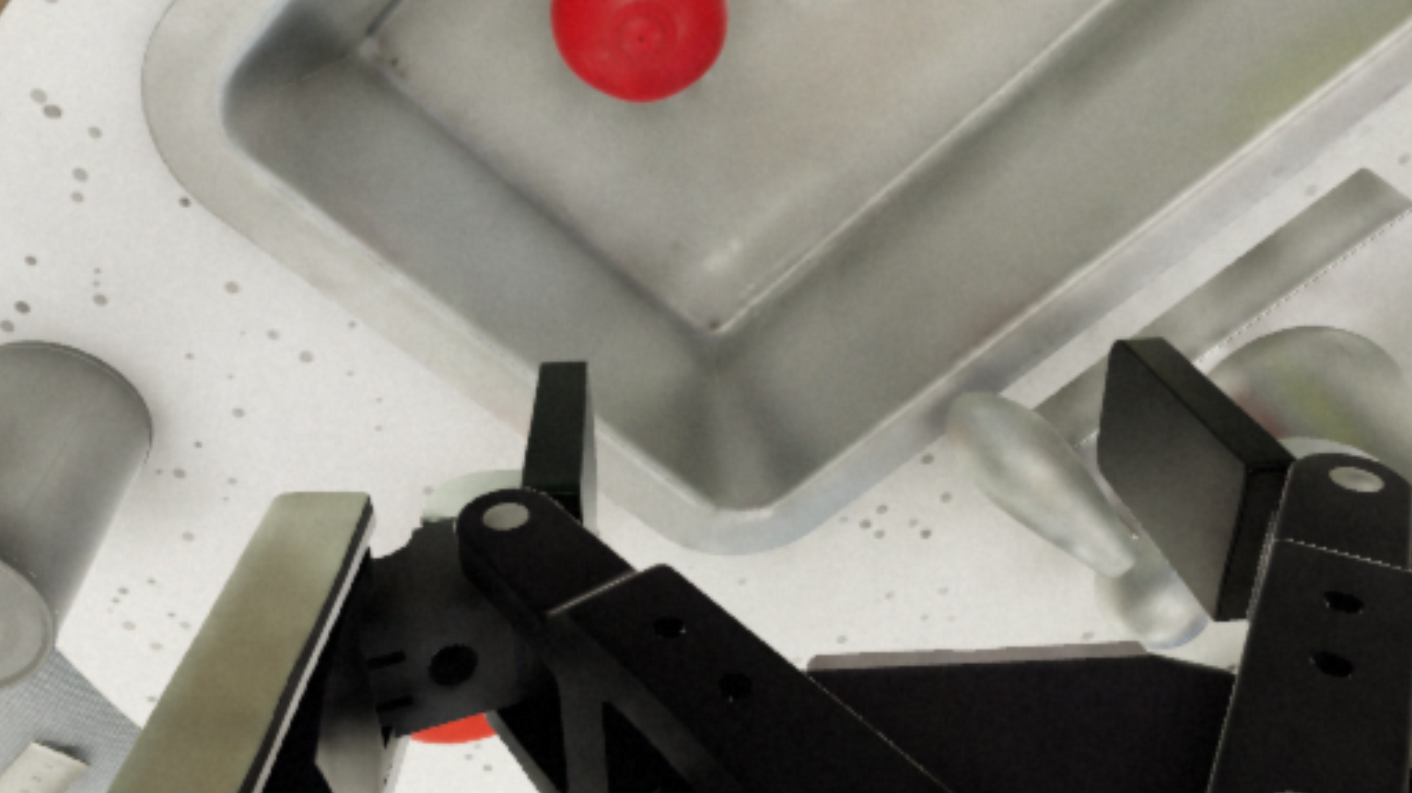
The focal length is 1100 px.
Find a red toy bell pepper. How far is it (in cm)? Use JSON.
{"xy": [642, 29], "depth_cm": 22.8}
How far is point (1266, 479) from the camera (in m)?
0.12
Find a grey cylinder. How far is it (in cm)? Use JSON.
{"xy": [17, 520], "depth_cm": 20.2}
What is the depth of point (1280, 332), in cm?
23.8
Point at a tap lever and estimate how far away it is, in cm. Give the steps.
Pixel: (1037, 495)
Edge pixels: (957, 398), (1190, 640)
Apparent span = √((1190 - 957)² + (640 - 398)²) = 336 px
True span ≈ 7.4 cm
Depth = focal length × true span / apparent span = 1100 × 7.4 / 336 = 24.2 cm
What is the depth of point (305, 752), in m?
0.09
